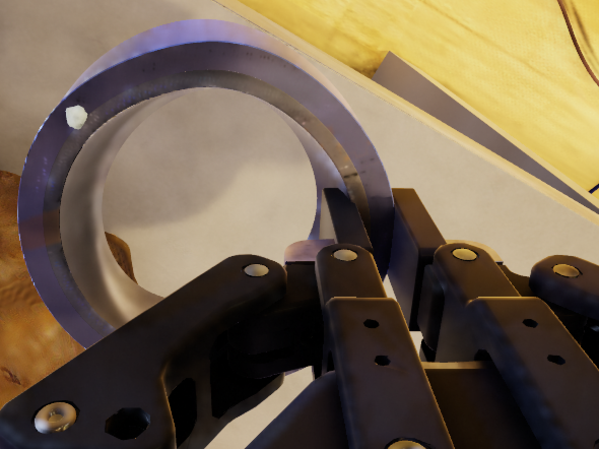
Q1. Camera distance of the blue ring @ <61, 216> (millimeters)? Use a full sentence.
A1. Looking through the camera, the blue ring @ <61, 216> is about 154 millimeters away.

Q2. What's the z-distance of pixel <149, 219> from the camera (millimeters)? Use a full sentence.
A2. The estimated depth of pixel <149, 219> from the camera is 285 millimeters.

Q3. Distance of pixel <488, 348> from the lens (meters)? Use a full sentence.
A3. In this image, the depth of pixel <488, 348> is roughly 0.10 meters.

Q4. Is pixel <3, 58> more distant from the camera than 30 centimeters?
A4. No

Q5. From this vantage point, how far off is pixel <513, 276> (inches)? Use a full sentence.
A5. In camera coordinates, pixel <513, 276> has a depth of 5 inches.

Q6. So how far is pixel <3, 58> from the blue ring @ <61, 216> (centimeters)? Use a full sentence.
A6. Measured in 3D, the distance from pixel <3, 58> to the blue ring @ <61, 216> is 13 centimeters.

